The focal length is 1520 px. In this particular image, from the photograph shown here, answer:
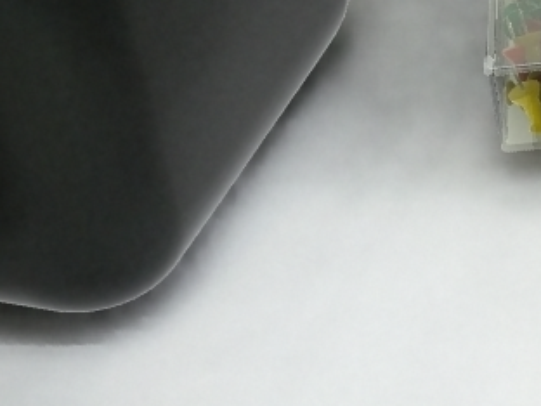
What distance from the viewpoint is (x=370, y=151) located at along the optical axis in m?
0.43

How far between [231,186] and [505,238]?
0.08 meters

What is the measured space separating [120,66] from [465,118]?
0.409ft

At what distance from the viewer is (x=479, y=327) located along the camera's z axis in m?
0.36

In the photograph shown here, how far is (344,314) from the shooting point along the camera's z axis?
37.5 cm

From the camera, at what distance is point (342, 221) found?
1.330 feet

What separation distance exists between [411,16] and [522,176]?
3.83 inches

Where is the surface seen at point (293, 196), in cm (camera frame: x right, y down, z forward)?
(0.6, -0.2, 41.9)

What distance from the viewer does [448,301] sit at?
0.37 m

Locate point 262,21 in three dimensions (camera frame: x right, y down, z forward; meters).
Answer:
(-0.002, -0.049, 0.411)

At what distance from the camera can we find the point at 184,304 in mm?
392

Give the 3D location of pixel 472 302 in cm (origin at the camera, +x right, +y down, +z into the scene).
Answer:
(4.9, 2.4, 36.8)

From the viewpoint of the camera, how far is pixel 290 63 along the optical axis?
1.428ft

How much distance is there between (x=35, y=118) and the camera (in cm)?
33.9

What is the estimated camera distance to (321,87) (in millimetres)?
460
